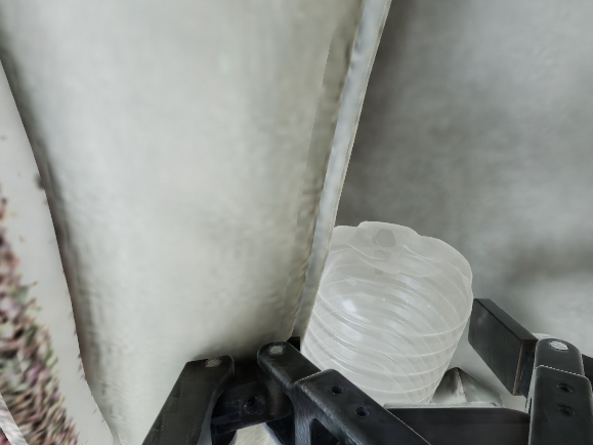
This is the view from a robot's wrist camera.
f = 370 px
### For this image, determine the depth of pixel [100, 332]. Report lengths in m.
0.099 m

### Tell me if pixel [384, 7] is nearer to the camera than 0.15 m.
yes

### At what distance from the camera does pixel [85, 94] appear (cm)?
6.8 cm

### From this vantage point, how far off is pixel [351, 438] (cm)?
7.2 cm

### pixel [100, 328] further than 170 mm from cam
no

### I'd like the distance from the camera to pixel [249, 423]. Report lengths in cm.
10.7 cm

